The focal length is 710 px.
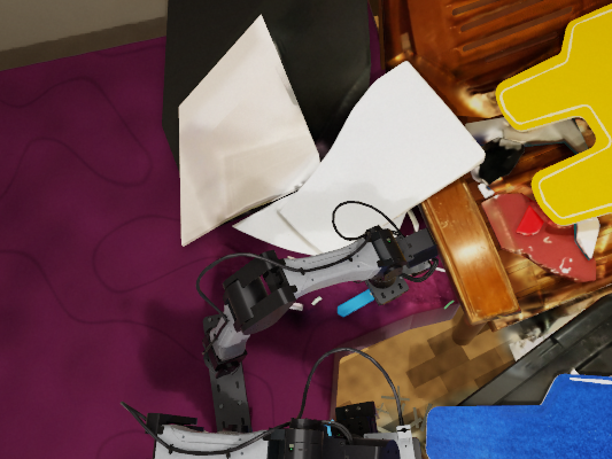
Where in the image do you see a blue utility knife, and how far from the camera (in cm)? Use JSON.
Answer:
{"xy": [358, 304], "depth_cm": 150.6}

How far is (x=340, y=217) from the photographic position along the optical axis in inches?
59.98

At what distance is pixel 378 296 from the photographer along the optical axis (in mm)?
1373

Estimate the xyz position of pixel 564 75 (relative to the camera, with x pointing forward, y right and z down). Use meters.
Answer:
(1.647, 0.598, -0.358)

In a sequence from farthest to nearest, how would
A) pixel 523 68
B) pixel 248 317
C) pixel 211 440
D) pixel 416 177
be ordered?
1. pixel 523 68
2. pixel 416 177
3. pixel 248 317
4. pixel 211 440

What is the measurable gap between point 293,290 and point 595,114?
916 millimetres

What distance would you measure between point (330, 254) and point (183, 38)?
0.844m

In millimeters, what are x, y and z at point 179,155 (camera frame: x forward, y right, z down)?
(1626, -291, -170)

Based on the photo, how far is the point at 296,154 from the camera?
1600 millimetres

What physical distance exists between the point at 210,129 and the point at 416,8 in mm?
540

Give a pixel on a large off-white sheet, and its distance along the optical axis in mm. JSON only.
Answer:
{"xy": [263, 146], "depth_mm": 1613}

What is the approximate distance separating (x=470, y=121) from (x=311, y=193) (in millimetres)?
526

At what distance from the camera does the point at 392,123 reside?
1567mm

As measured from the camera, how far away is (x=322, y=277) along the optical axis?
113.5 cm

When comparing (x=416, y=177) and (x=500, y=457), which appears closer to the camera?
(x=500, y=457)

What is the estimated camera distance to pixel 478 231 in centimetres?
147.9

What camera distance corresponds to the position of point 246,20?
68.48 inches

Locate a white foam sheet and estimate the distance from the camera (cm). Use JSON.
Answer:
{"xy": [266, 219], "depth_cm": 155.9}

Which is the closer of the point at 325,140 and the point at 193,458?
the point at 193,458

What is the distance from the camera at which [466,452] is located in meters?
1.427
